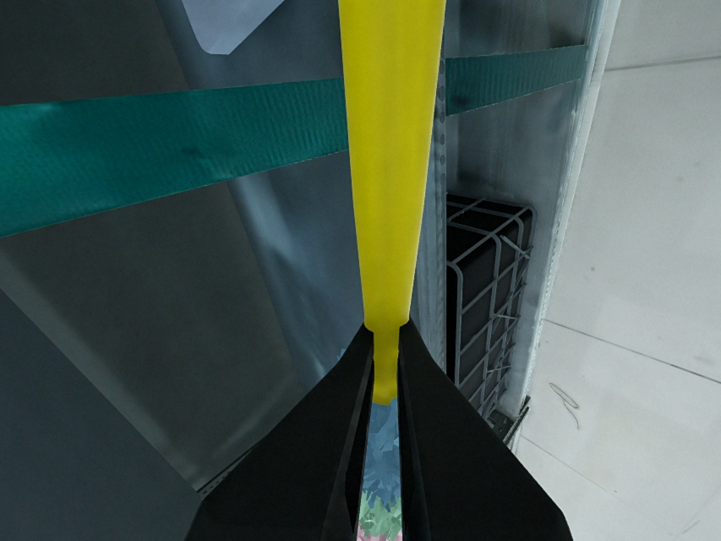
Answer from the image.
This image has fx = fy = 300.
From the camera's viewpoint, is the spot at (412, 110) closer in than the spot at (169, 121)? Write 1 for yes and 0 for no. 1
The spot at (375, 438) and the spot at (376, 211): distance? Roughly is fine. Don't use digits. nine centimetres
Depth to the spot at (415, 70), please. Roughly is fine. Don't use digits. five centimetres
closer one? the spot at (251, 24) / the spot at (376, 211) the spot at (376, 211)
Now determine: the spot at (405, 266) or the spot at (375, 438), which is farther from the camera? the spot at (375, 438)
